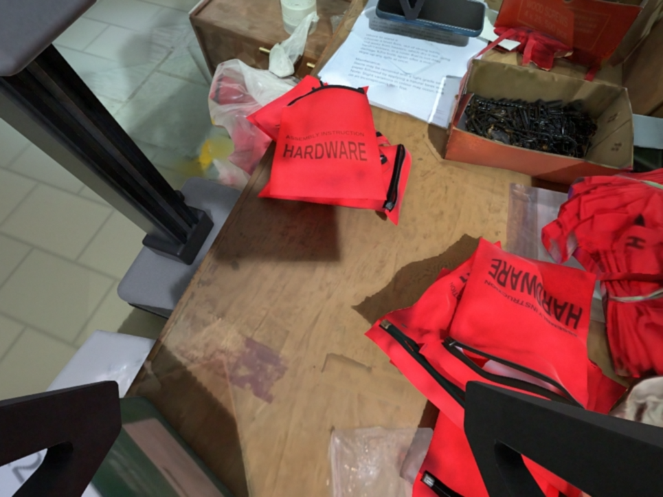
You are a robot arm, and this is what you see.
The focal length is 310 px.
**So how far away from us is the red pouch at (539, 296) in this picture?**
29.0 cm

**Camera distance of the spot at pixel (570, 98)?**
42.6 cm

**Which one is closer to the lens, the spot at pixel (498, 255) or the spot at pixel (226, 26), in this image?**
the spot at pixel (498, 255)

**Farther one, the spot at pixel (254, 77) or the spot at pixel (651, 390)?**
the spot at pixel (254, 77)

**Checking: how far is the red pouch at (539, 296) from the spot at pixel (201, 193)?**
101.0 cm

